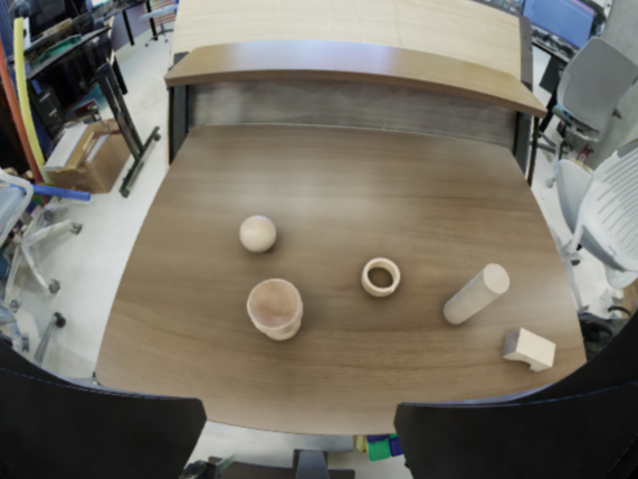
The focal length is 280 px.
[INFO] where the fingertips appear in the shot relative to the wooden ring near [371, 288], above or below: Below.
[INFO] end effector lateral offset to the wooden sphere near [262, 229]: Left: 2.0in.
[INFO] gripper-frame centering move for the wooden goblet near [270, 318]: Left: 1.3in and down: 1.5in.
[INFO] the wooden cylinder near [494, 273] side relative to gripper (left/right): Right.
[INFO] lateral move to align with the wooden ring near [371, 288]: Right: 2.6in.
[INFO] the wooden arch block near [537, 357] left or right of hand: Right.
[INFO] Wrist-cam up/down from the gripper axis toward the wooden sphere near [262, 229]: Up.
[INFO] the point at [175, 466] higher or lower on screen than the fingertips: Lower.
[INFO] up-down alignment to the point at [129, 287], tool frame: Down: 1.5in.
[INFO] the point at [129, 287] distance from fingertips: 11.9in.
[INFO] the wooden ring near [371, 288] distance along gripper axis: 7.7in.
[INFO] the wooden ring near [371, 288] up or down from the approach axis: Down.
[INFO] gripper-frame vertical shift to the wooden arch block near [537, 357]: Down: 3.7in.
